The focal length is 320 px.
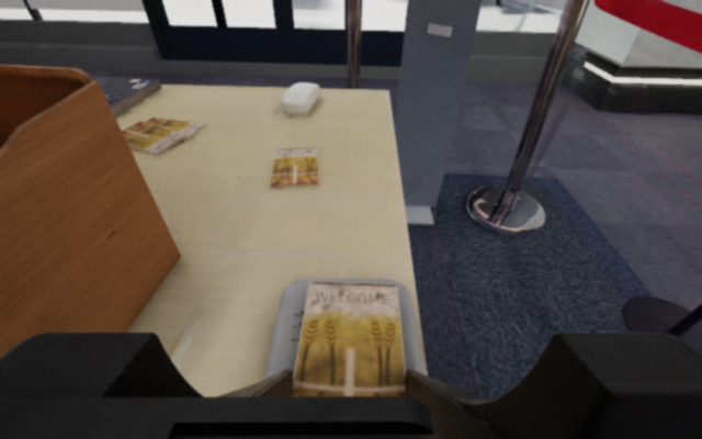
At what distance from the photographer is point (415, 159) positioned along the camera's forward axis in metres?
1.365

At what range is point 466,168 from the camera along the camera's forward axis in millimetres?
1836

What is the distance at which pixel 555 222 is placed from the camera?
4.825 ft

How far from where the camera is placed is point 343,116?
1.628 feet

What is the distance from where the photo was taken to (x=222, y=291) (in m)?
0.242

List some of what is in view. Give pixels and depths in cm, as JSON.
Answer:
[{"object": "belt posts", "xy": [493, 211], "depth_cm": 147.5}, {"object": "white mouse", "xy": [297, 93], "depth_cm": 49.0}, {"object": "welcome card", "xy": [286, 166], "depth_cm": 37.7}]

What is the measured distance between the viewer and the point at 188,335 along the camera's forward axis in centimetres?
21.4

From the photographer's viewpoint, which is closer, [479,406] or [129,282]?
[479,406]

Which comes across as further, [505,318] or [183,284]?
[505,318]

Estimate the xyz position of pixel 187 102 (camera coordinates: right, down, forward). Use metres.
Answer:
(-0.275, -0.196, 0.535)

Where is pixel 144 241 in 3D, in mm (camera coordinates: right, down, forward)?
(-145, 16, 223)

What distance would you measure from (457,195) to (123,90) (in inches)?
56.34

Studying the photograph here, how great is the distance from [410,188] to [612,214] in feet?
3.238

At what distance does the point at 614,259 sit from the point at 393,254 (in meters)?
1.460

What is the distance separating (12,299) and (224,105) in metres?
0.445

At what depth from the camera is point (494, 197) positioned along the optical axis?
1.559 m

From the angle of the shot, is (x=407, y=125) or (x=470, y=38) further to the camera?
(x=407, y=125)

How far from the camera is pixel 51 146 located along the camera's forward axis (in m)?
0.155
